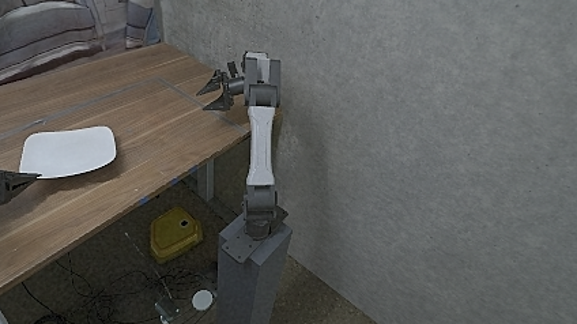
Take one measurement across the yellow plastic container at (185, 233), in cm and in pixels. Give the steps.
Actual size ≈ 24.0 cm
Edge pixels: (161, 215), (184, 253)
Apparent size = √((184 - 161)² + (253 - 215)²) = 44 px
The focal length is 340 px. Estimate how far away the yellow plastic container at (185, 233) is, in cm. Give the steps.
Depth = focal length · actual size / apparent size = 340 · 24.0 / 44 = 185.5 cm
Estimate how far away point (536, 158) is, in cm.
89.4
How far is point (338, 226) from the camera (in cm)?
148.6
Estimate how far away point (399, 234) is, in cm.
129.6
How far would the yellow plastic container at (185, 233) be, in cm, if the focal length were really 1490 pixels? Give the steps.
Depth = focal length · actual size / apparent size = 1490 · 24.0 / 44 = 812.7 cm
